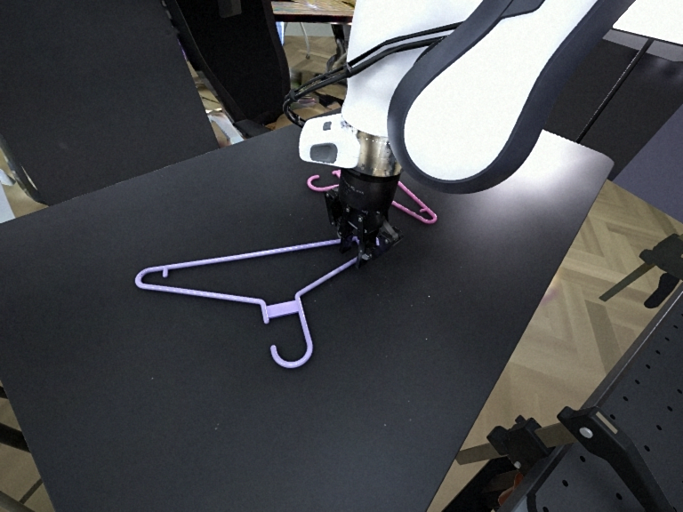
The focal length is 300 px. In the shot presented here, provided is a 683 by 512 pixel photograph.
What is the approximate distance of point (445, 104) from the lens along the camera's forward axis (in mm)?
182

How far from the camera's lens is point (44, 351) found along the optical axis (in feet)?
1.188

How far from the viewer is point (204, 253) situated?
487 millimetres

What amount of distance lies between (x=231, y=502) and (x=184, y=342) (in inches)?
7.27

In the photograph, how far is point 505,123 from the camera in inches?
7.00

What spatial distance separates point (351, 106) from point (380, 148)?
0.164 ft

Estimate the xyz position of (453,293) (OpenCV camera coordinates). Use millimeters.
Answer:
(179, 60, 487)

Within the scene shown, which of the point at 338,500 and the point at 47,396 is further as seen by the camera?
the point at 47,396

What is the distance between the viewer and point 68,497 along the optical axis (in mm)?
279

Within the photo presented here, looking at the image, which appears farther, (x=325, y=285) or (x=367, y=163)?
(x=325, y=285)

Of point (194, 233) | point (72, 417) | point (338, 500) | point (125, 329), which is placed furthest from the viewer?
point (194, 233)

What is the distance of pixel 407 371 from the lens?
15.50 inches

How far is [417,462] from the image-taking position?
0.327 meters

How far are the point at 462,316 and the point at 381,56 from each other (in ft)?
1.190

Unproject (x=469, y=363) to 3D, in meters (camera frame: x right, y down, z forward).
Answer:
(0.172, 0.144, 0.410)

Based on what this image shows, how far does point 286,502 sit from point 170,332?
241 mm

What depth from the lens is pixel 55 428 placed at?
0.313 metres
